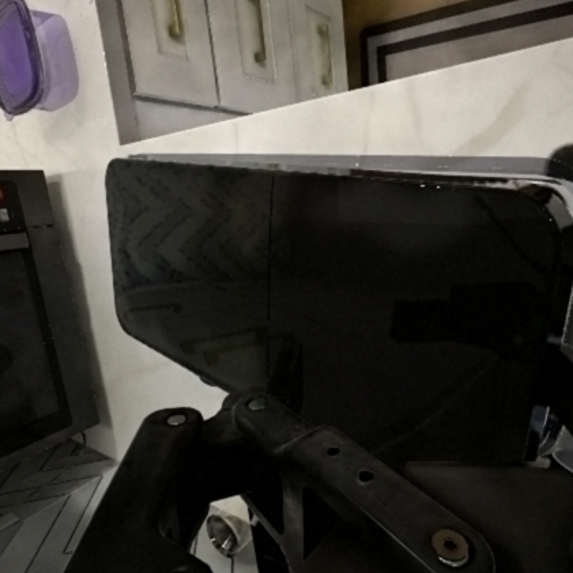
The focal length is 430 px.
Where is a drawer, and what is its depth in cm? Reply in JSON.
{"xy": [319, 45], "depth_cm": 120.1}
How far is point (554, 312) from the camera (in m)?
0.134
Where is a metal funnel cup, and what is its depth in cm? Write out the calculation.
Pixel: (230, 549)
Edges: (213, 514), (235, 557)
Apparent size = √((235 - 213)² + (557 - 514)²) = 48 px
Actual size ≈ 6.7 cm
Distance from the camera = focal length · actual size / apparent size = 430 · 6.7 / 48 = 60.0 cm
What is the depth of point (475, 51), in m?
1.225
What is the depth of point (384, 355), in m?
0.171
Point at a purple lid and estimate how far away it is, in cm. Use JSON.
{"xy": [25, 68], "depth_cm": 70.4}
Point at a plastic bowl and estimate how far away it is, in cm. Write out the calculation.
Pixel: (61, 91)
Edges: (51, 13), (51, 112)
Apparent size = 112 - 13 = 99 px
Actual size ≈ 16.2 cm
Distance from the camera = focal length · actual size / apparent size = 430 · 16.2 / 99 = 70.4 cm
